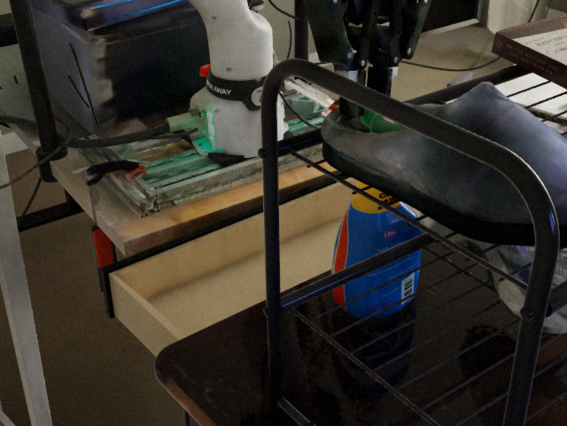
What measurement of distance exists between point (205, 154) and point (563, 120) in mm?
1231

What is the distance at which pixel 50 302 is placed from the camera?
236.5 cm

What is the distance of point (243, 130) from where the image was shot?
4.708 feet

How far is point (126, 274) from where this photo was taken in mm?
1206

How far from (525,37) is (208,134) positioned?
0.694 m

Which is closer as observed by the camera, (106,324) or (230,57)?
(230,57)

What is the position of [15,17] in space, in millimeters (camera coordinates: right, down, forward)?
(-470, -343, 1430)

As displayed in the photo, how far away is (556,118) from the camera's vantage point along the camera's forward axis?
2282mm

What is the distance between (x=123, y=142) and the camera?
1474 millimetres

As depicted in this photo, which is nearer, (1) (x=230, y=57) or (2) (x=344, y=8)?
(2) (x=344, y=8)

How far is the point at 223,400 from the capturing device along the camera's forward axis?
0.891 meters

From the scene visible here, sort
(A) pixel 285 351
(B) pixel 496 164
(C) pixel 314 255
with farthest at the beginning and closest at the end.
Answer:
(C) pixel 314 255 > (A) pixel 285 351 > (B) pixel 496 164

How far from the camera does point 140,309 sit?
1.135 m

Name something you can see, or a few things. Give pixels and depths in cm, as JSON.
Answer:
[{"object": "black metal shoe rack", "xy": [399, 112], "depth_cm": 55.5}]

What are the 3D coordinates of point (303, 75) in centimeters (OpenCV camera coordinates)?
(1.5, -10.5, 62.8)

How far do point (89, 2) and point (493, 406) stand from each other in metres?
1.067

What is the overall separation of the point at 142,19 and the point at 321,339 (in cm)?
85.9

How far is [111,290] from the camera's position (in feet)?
3.960
